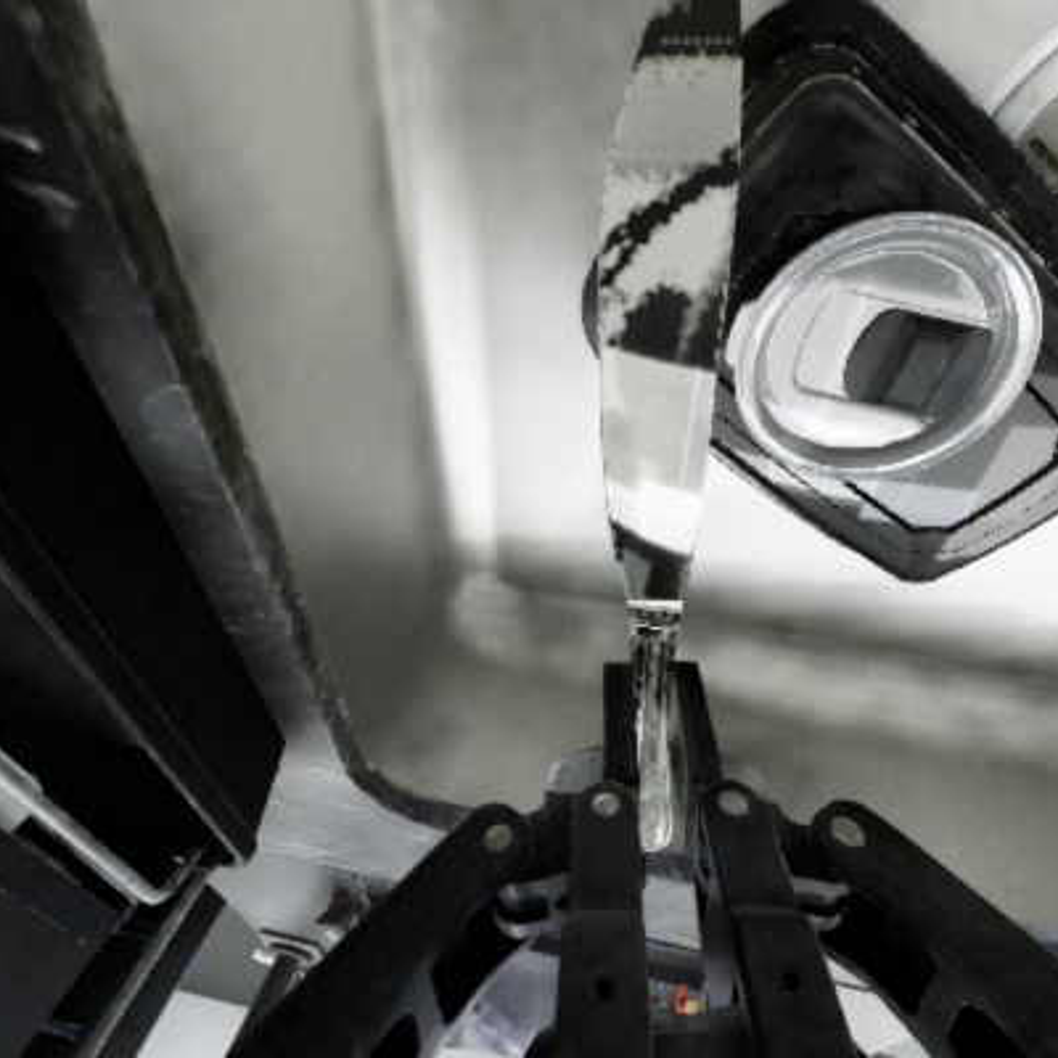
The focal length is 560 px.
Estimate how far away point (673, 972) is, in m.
0.43
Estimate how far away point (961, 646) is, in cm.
33.9
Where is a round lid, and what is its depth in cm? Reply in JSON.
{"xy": [895, 326], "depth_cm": 18.1}
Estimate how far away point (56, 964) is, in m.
0.15
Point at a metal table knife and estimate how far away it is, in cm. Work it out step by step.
Location: (654, 448)
Endpoints: (600, 416), (711, 427)
Size in pixels = sqrt((711 - 600)**2 + (427 - 416)**2) = 112 px
True size ~ 2.0 cm
Depth = focal length * true size / size in pixels = 560 * 2.0 / 112 = 10.0 cm
